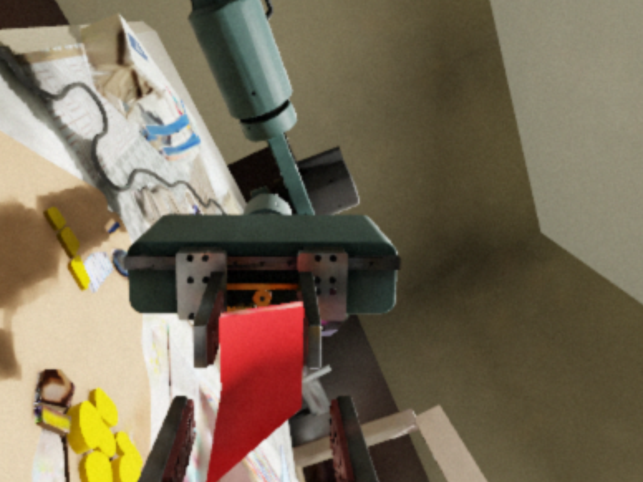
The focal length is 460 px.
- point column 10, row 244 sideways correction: 17.3 centimetres left
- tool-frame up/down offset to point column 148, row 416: 12.8 centimetres down
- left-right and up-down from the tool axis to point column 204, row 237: 3.6 centimetres left, 4.4 centimetres up
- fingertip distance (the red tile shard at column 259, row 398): 1.0 centimetres
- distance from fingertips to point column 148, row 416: 24.6 centimetres
